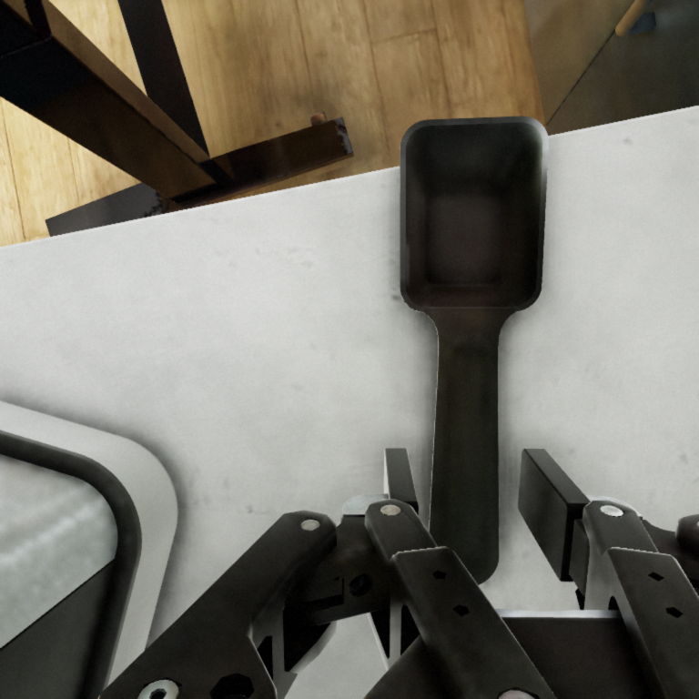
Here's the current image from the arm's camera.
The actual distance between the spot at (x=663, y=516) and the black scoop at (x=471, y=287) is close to 4.0 inches.
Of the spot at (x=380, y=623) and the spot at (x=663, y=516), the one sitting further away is the spot at (x=663, y=516).
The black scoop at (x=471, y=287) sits 7.0 inches from the camera.
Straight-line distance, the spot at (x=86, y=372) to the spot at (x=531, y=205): 6.5 inches.
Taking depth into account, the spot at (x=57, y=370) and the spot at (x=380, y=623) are 5.9 inches apart.
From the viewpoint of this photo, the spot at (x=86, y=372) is 7.7 inches away.
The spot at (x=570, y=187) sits 7.1 inches from the camera.
